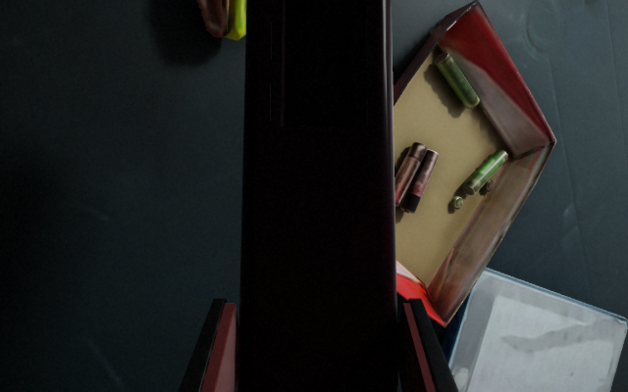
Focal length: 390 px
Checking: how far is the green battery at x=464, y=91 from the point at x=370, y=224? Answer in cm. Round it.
Roughly 19 centimetres.

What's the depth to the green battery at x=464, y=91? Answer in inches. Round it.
Roughly 11 inches.

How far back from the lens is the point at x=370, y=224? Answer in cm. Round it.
Roughly 11 centimetres.

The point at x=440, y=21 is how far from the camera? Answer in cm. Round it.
Roughly 26 centimetres.

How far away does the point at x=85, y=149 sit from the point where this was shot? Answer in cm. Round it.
Roughly 18 centimetres.

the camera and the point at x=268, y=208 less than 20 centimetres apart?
Yep.

